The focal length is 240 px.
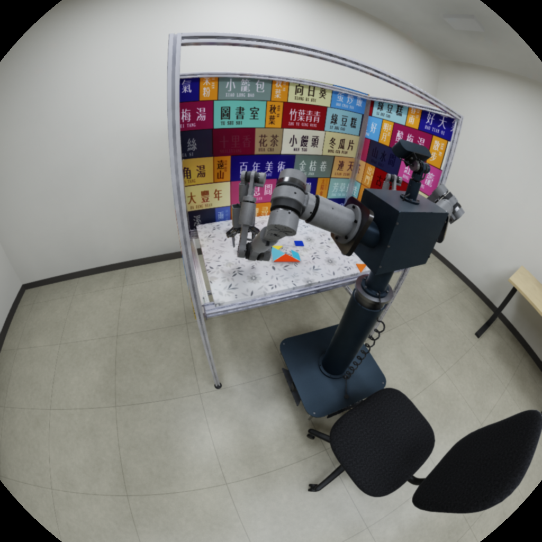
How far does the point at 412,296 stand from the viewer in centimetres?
213.4

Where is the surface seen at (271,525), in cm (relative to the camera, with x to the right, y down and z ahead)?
(0.4, 130.6, 70.2)

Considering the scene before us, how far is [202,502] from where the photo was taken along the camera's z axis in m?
0.775

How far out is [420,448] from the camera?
66.7 cm

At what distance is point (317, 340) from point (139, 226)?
184.3 centimetres

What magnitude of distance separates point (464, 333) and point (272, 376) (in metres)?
1.962

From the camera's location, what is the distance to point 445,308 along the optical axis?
2.018 metres

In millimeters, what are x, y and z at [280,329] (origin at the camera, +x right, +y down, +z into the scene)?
(75, 445, 1759)

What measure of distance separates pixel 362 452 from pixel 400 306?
5.396ft

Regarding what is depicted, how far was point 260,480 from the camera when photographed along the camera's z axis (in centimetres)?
91.6

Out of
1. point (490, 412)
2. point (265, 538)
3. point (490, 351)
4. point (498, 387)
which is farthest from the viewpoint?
point (490, 351)

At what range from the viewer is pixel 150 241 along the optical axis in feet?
6.909

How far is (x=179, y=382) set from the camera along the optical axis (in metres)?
1.338

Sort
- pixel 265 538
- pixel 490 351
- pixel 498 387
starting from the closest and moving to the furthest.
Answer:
pixel 265 538
pixel 498 387
pixel 490 351

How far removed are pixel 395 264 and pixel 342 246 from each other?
200mm

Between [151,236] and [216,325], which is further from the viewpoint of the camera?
[151,236]

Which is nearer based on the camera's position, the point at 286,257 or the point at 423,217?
the point at 423,217

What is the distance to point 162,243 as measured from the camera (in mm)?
2174

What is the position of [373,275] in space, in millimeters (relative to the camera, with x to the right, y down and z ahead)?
(375, 16, 805)

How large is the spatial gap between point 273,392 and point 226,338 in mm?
528

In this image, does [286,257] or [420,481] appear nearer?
[420,481]

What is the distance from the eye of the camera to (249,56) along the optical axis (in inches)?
53.34

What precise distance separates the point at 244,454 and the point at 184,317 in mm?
1115
